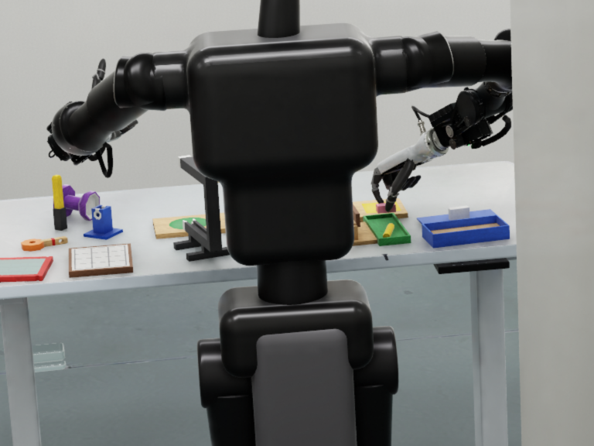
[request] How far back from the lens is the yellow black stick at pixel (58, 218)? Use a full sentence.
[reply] The camera's distance to the yellow black stick at pixel (58, 218) comes out to 4.59 meters.
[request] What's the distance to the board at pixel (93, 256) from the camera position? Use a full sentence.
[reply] The camera is separated from the board at pixel (93, 256) by 4.38 meters.
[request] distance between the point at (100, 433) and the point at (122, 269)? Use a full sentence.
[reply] Measured point to point, the point at (100, 433) and the point at (122, 269) are 1.16 meters apart.
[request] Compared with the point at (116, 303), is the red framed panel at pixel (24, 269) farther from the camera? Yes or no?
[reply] No.
